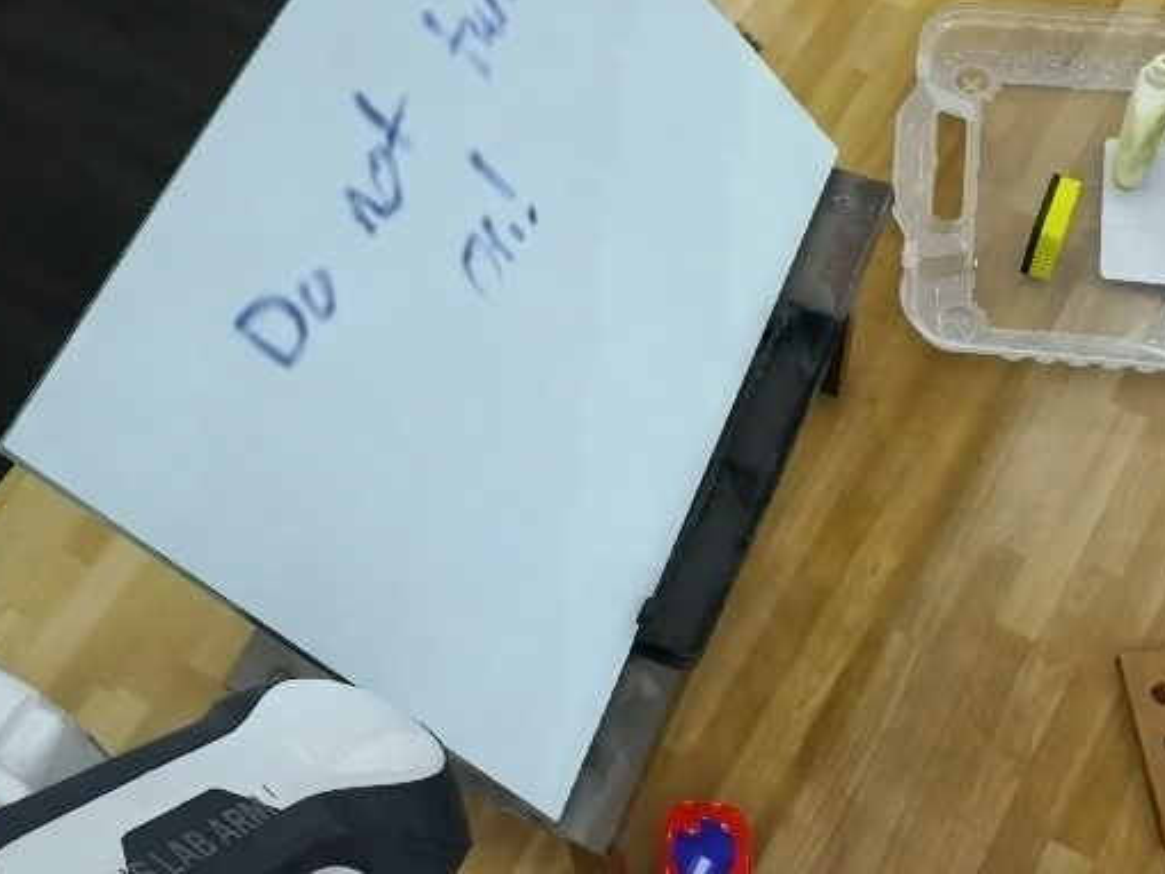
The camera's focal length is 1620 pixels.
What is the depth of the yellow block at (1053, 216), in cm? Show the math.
Actual size ≈ 6.5 cm
Edges: (1034, 274), (1066, 178)
Apparent size = sqrt((1066 - 1034)^2 + (274 - 178)^2) = 101 px
Depth = focal length * actual size / apparent size = 1620 * 6.5 / 101 = 104.3 cm
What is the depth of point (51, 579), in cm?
101.9
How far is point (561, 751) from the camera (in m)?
0.726
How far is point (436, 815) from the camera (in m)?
0.525
